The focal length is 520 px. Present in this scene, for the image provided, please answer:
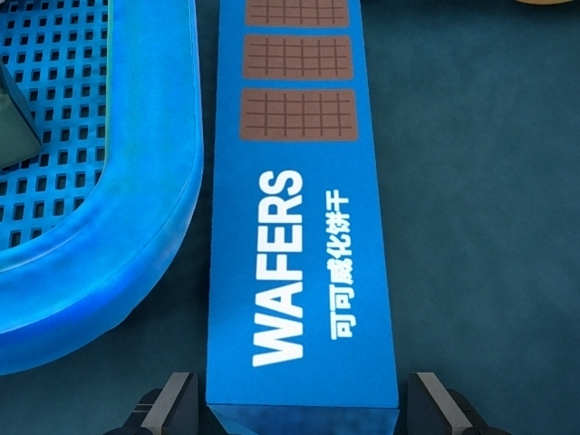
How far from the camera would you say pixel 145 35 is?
0.105 m

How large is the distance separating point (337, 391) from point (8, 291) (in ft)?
0.240

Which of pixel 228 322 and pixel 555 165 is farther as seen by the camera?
pixel 555 165

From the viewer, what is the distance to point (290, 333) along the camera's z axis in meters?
0.126

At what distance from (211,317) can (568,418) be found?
12.1cm

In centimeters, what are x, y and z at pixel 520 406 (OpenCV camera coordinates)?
(7.5, 6.1, 16.7)

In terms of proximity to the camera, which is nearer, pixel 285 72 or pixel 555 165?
pixel 285 72

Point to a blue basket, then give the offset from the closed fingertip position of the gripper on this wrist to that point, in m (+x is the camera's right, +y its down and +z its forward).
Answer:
[144, 91], offset (-0.031, -0.081, -0.063)

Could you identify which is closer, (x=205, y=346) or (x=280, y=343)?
(x=280, y=343)

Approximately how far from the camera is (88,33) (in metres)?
0.252

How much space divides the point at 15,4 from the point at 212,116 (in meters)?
0.123

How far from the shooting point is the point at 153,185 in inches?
3.41

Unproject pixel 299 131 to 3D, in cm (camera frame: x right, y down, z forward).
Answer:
(0.3, -2.6, 15.9)

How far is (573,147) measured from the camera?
0.720ft

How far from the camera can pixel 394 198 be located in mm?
206

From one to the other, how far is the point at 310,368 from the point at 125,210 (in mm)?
61

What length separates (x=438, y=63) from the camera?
9.58 inches

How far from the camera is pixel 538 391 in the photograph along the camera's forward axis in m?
0.170
